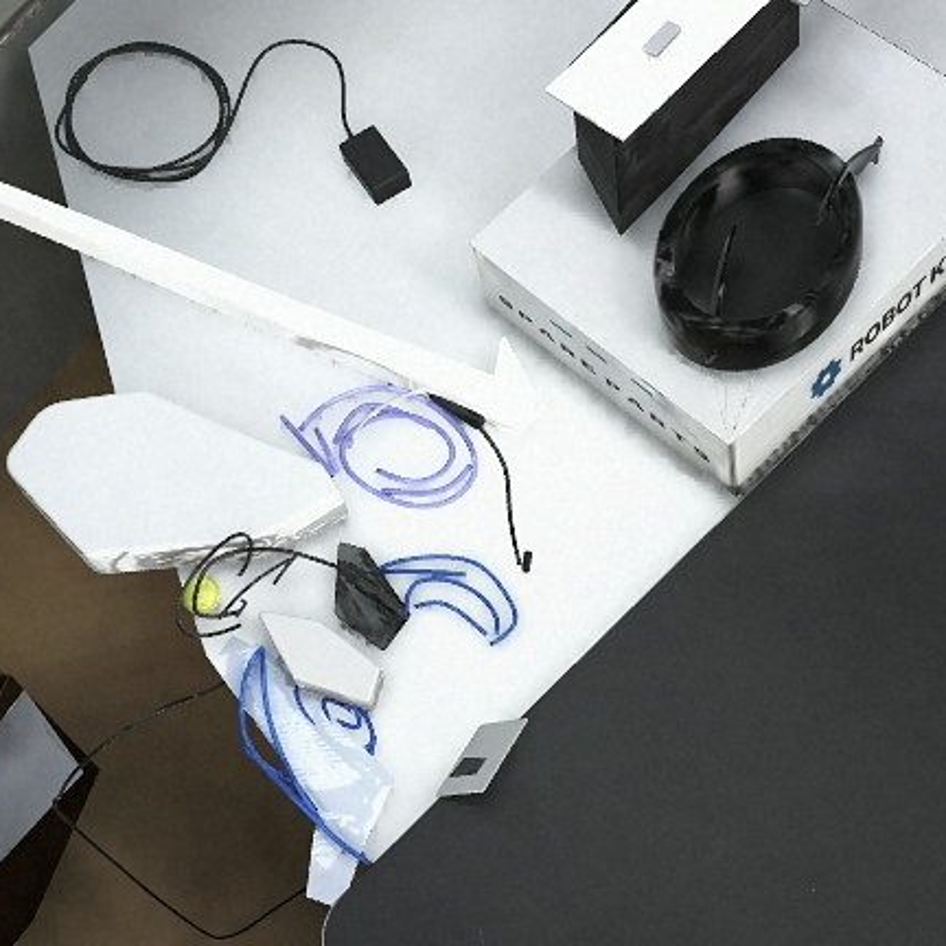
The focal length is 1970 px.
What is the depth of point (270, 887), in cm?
246.2
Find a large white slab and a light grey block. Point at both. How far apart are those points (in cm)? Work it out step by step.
Large white slab: pixel (185, 485), depth ≈ 187.0 cm
Light grey block: pixel (296, 642), depth ≈ 178.3 cm
Difference in the image plane ≈ 17.8 cm
Depth difference = 187.0 − 178.3 = 8.7 cm
Total distance = √(difference in the image plane² + depth difference²) = √(17.8² + 8.7²) = 19.8 cm
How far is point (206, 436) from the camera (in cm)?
188.9
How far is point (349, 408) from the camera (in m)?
1.923
